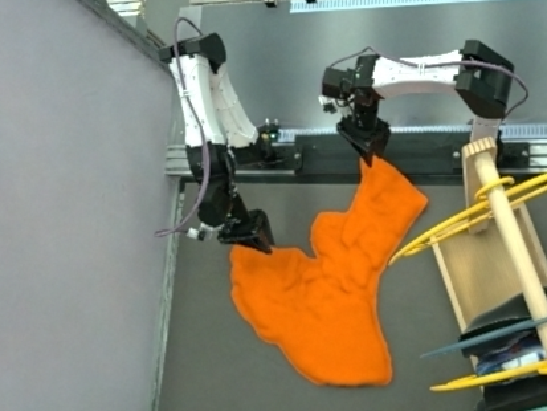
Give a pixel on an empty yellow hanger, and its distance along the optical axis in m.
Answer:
[411,245], 0.758 m

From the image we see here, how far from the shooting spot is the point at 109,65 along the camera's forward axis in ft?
4.553

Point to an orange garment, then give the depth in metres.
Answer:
(362,243), 1.235 metres

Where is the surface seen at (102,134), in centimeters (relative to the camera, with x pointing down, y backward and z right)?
(-16.4, -135.4, -38.2)

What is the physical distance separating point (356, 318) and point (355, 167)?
408 mm

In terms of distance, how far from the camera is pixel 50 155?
121.7cm

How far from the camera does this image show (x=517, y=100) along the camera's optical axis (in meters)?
1.174

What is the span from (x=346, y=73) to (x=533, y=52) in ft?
1.868

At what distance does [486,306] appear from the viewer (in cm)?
107.3

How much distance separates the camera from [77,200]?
1.273 metres

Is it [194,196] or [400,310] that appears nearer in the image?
[400,310]

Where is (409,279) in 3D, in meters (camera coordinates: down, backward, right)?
(0.189, -1.184, 0.359)

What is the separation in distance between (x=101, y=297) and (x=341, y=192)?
0.649m

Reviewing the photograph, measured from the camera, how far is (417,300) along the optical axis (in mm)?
1162

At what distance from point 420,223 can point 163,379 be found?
0.820m

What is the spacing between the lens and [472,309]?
1.086m

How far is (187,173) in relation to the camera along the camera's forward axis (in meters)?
1.524
